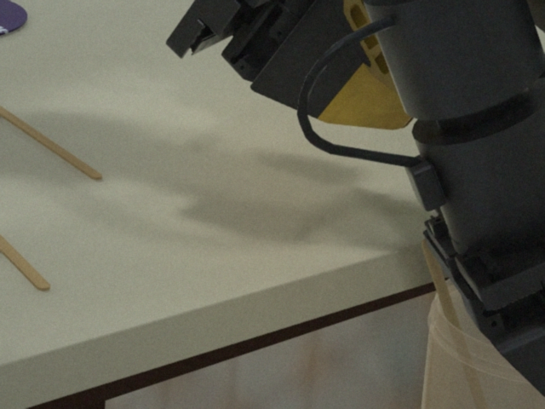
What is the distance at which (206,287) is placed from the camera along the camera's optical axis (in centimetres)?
60.6

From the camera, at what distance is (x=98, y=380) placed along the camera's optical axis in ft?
1.863

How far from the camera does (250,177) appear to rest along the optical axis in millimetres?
722

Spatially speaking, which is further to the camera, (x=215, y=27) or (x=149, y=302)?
(x=215, y=27)

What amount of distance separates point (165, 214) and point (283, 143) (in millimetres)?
117

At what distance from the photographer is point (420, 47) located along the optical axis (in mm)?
531

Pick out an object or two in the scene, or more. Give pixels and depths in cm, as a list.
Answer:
- wooden stick [47,143]: 74.0 cm

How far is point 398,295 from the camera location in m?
0.761

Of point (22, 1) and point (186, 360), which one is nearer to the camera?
point (186, 360)

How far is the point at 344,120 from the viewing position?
25.63 inches

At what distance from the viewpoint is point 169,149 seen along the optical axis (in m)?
0.749

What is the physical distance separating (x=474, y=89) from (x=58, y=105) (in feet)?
1.073

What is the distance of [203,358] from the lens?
68.4 centimetres

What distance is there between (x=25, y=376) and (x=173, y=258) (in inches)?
4.17

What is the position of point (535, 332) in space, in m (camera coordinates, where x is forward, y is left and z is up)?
(0.569, -0.102, -0.050)

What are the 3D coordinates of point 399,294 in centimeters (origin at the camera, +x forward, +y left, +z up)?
(76.2, -6.6, -4.7)

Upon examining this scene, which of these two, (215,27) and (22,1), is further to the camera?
(22,1)

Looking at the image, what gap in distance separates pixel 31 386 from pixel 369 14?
0.614 feet
